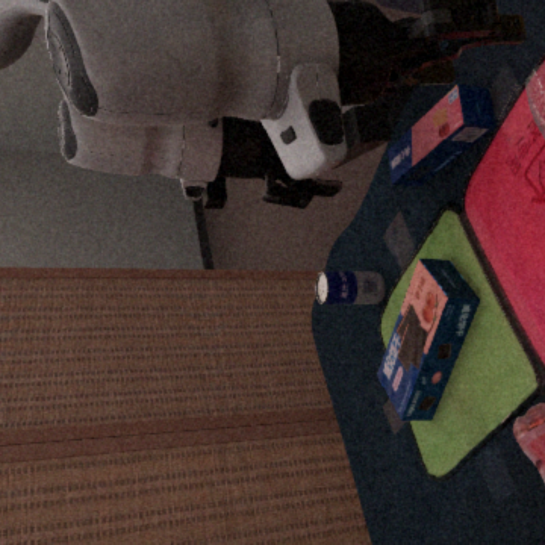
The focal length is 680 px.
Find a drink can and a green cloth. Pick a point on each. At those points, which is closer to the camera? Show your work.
Drink can: at (367, 291), depth ~ 109.3 cm
Green cloth: at (477, 417), depth ~ 86.6 cm
Comparison: 86.6 < 109.3
Closer: green cloth
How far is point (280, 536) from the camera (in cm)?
141.7
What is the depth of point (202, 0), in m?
0.425
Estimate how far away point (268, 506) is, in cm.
144.0
